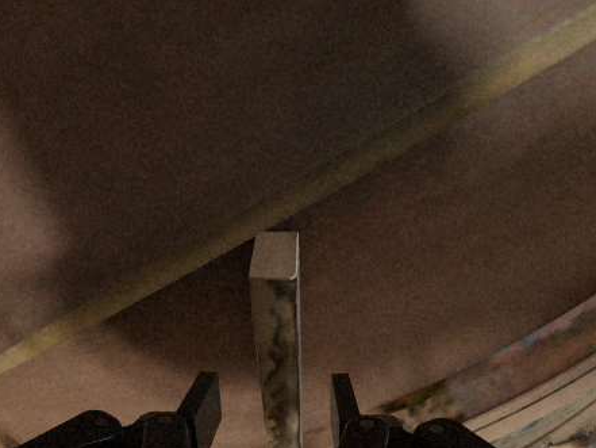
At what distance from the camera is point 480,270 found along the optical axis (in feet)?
0.65

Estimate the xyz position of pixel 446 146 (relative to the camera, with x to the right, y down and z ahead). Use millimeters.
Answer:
(63, -32, 166)

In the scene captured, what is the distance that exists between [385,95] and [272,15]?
0.133ft

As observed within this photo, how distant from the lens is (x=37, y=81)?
114 mm

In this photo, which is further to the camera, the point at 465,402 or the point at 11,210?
the point at 465,402

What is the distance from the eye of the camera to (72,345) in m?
0.23

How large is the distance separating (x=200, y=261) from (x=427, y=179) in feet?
0.33

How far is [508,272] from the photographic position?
0.650 ft

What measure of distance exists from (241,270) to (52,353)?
6.28 inches

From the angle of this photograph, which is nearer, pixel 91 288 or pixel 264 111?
pixel 264 111

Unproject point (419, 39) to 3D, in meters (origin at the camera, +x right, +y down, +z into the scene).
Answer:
(0.035, -0.053, 0.108)

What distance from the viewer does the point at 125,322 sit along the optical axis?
0.22 metres

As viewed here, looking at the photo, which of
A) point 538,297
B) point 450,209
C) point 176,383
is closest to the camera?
point 450,209

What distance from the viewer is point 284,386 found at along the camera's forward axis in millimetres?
187

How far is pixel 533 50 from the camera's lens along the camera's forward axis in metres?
0.11

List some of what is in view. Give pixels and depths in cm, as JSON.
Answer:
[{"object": "weathered wooden block", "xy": [285, 330], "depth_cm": 16.9}]

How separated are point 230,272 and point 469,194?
0.12 metres

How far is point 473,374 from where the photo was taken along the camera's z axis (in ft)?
0.74
